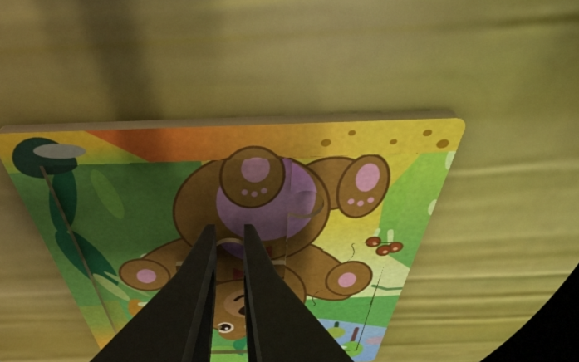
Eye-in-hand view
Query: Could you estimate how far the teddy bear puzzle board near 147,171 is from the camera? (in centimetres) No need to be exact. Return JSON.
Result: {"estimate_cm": 13}
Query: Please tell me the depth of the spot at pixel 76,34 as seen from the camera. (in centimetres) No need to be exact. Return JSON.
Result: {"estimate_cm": 10}
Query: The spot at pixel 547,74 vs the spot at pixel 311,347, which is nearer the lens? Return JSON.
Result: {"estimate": "spot at pixel 311,347"}
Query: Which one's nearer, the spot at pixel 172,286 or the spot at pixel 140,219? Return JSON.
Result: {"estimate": "spot at pixel 172,286"}
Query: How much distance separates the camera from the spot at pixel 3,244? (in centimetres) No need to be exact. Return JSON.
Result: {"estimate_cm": 14}
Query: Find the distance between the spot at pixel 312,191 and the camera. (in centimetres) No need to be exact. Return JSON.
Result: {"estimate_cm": 14}
